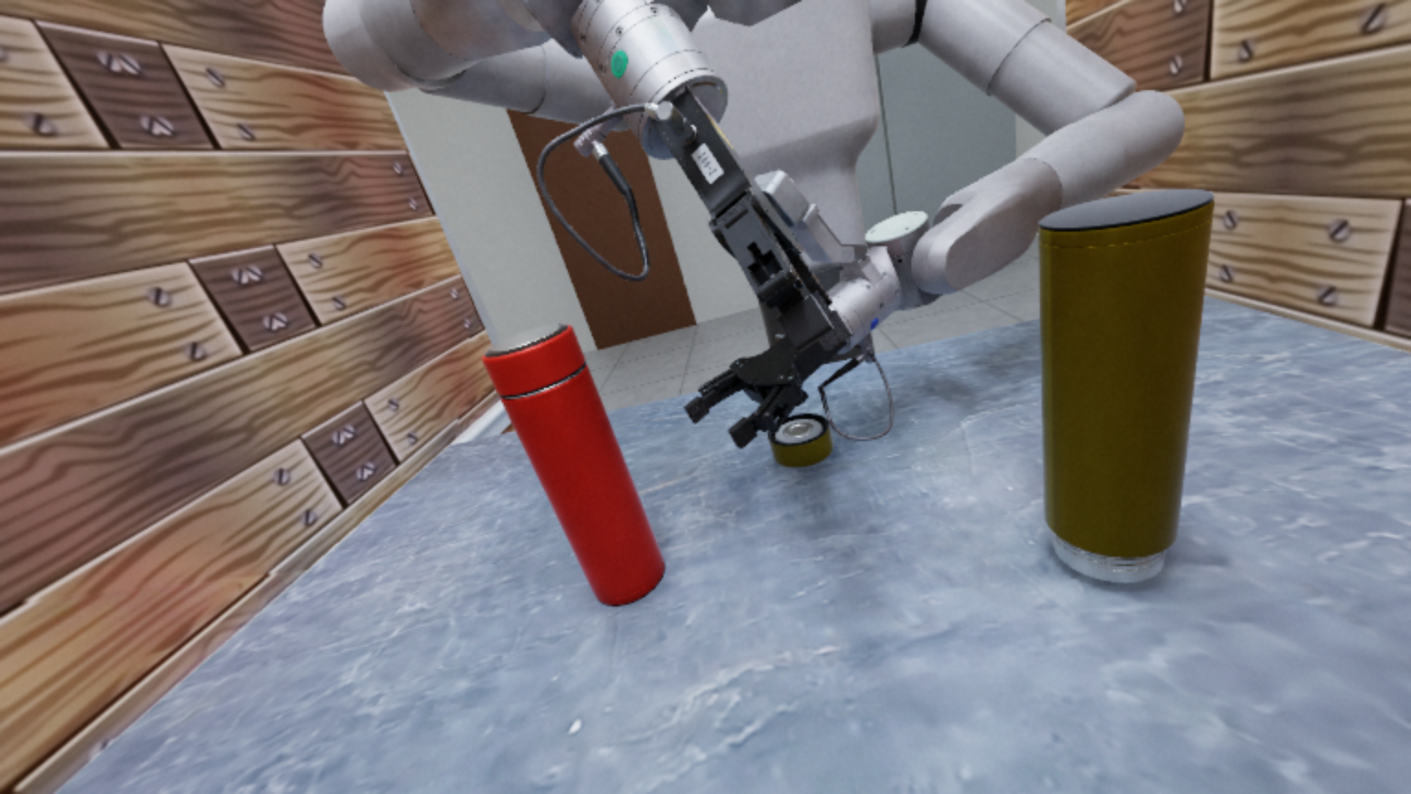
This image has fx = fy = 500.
1. Grasp planning: width of the red thermos bottle at (621, 570) in millimeters?
63 mm
2. the red thermos lid at (515, 359), width
Answer in millimeters.
62 mm
3. Along its longest axis, how long is the olive-yellow thermos at (1147, 247) in millimeters?
220 mm
